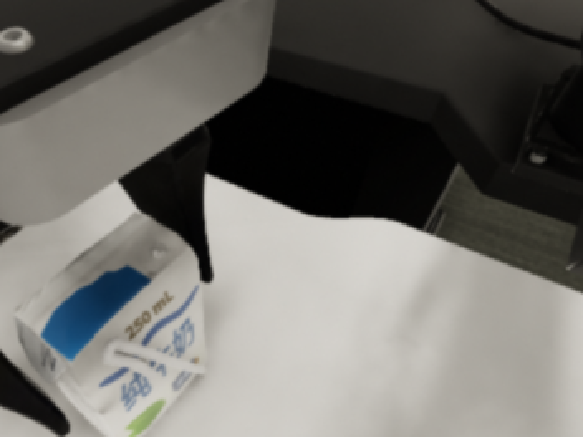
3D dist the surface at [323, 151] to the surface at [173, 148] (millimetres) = 500
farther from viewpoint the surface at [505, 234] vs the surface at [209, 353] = surface at [505, 234]
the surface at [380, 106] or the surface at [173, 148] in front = surface at [173, 148]
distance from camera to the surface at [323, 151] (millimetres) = 648
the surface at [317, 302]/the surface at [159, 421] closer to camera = surface at [159, 421]
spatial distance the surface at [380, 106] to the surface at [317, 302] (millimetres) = 218
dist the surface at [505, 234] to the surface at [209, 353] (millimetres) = 1274
